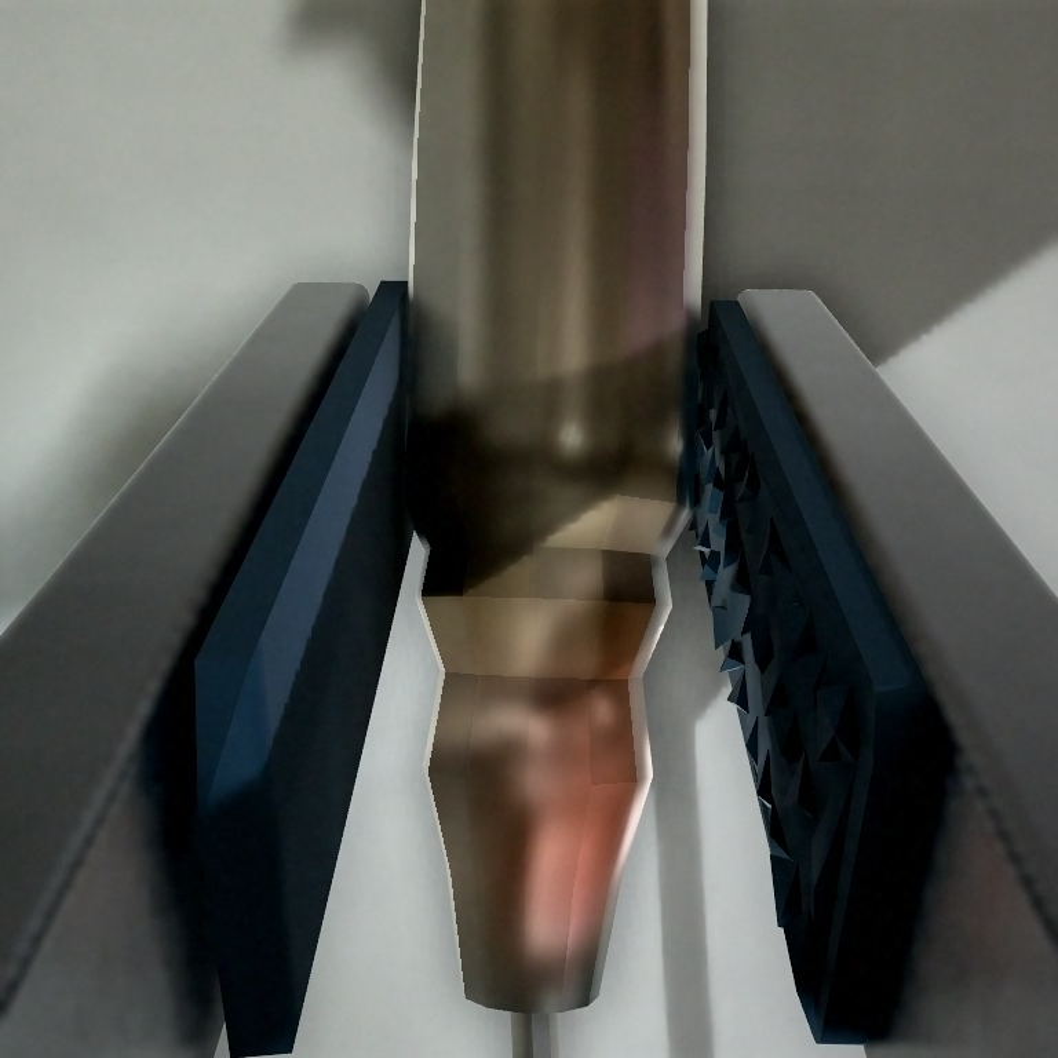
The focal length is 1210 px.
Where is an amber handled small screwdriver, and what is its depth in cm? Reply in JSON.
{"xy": [550, 708], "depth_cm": 8.2}
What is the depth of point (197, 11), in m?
0.117
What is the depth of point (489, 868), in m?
0.082
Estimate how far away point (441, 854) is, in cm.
10.8
